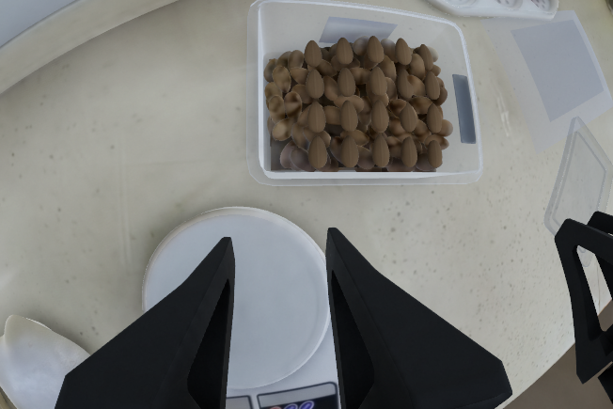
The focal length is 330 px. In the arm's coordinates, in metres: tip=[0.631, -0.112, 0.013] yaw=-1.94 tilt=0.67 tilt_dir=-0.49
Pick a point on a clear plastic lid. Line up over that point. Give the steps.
Clear plastic lid: pixel (573, 182)
Going straight down, the gripper lands at: (265, 226)
Error right in the picture ~ 0.391 m
Error up in the picture ~ 0.030 m
Picture right, in the arm's axes = (cos(yaw), sin(yaw)) = (cos(-1.94), sin(-1.94)) = (-0.361, -0.933)
Picture up, in the arm's axes = (-sin(yaw), cos(yaw)) = (0.933, -0.361)
Move = error right * picture right + error up * picture up = 0.391 * (-0.361, -0.933) + 0.030 * (0.933, -0.361) = (-0.113, -0.376) m
Target = tip + move = (0.631, -0.112) + (-0.113, -0.376) = (0.518, -0.488) m
Length of the move = sqrt((-0.113)**2 + (-0.376)**2) = 0.393 m
Already lined up (within 0.02 m)? 0.393 >= 0.02, so no
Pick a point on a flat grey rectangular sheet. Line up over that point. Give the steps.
Flat grey rectangular sheet: pixel (550, 70)
Going straight down, the gripper lands at: (265, 226)
Error right in the picture ~ 0.357 m
Error up in the picture ~ 0.171 m
Picture right, in the arm's axes = (cos(yaw), sin(yaw)) = (cos(-1.94), sin(-1.94)) = (-0.361, -0.933)
Picture up, in the arm's axes = (-sin(yaw), cos(yaw)) = (0.933, -0.361)
Move = error right * picture right + error up * picture up = 0.357 * (-0.361, -0.933) + 0.171 * (0.933, -0.361) = (0.031, -0.395) m
Target = tip + move = (0.631, -0.112) + (0.031, -0.395) = (0.662, -0.507) m
Length of the move = sqrt(0.031**2 + (-0.395)**2) = 0.396 m
Already lined up (within 0.02 m)? 0.396 >= 0.02, so no
